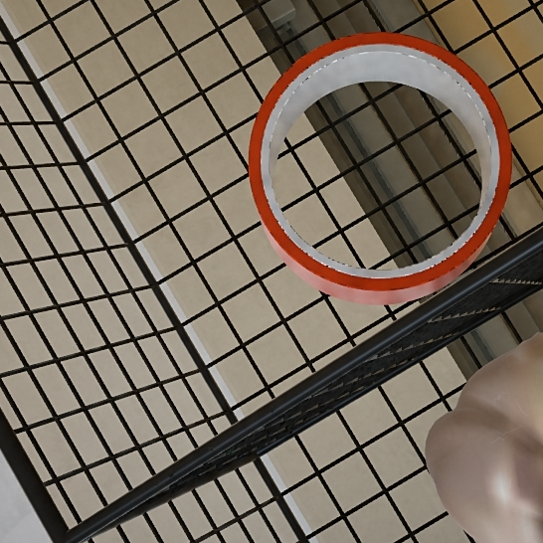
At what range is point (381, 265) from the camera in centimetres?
36.9

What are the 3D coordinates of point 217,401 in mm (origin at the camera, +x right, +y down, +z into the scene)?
(-11, 26, 367)

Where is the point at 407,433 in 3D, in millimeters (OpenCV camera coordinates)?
(27, 32, 364)

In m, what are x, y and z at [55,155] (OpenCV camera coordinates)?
(-0.043, -0.023, 0.365)

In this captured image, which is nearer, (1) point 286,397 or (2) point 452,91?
(1) point 286,397

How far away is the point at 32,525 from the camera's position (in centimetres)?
66.5

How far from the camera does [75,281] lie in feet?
1.122

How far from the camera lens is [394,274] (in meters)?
0.344

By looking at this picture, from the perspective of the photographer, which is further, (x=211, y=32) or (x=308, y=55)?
(x=211, y=32)

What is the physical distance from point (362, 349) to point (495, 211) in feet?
0.293

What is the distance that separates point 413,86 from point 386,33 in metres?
0.024

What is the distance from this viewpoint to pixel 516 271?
290 millimetres

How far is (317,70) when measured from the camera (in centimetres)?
34.9

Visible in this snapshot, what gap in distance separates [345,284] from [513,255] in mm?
95

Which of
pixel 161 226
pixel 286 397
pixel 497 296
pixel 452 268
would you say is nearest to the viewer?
pixel 286 397

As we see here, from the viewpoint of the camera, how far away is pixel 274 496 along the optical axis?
0.363 meters

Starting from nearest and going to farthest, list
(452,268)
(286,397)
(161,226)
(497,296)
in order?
(286,397) < (497,296) < (452,268) < (161,226)

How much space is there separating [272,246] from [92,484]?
0.252ft

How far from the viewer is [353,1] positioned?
1.234 ft

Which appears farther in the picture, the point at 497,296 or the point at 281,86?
the point at 281,86

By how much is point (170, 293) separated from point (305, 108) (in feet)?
1.022

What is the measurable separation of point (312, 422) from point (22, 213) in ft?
0.235

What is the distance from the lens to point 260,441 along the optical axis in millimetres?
327
